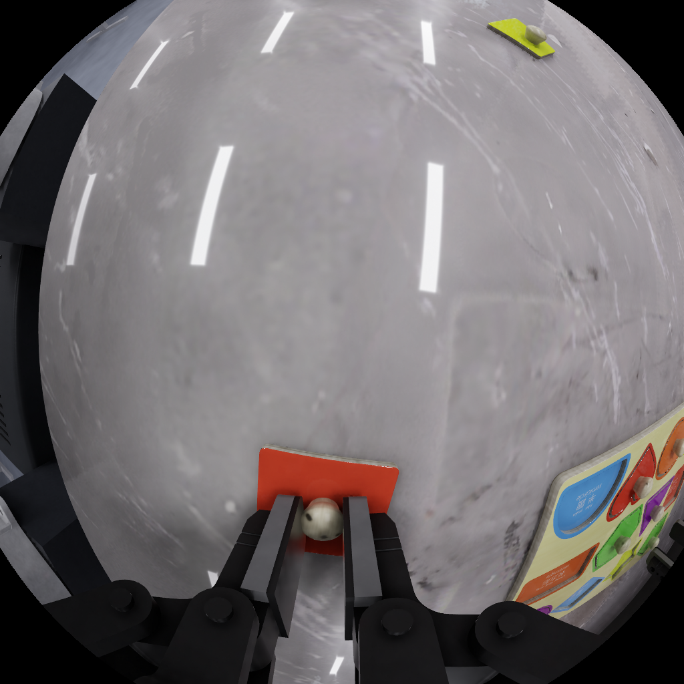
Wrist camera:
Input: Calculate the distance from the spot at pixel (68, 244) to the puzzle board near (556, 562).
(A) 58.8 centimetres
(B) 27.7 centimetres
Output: (B) 27.7 centimetres
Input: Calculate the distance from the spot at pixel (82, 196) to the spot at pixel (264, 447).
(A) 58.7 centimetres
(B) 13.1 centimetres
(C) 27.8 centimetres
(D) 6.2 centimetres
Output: (B) 13.1 centimetres
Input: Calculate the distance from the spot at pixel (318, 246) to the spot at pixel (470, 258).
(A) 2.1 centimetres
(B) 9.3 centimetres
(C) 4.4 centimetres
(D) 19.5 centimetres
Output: (C) 4.4 centimetres
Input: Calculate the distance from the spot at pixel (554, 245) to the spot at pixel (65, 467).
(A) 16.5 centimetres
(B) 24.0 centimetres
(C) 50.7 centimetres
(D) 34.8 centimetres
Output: (B) 24.0 centimetres
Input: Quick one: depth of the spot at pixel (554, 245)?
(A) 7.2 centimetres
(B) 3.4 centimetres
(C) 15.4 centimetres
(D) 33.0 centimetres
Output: (A) 7.2 centimetres
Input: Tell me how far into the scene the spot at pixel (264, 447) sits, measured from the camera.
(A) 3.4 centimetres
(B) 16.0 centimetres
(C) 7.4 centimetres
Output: (C) 7.4 centimetres
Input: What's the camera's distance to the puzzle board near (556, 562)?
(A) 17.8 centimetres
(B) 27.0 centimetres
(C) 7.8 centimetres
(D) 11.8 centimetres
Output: (C) 7.8 centimetres
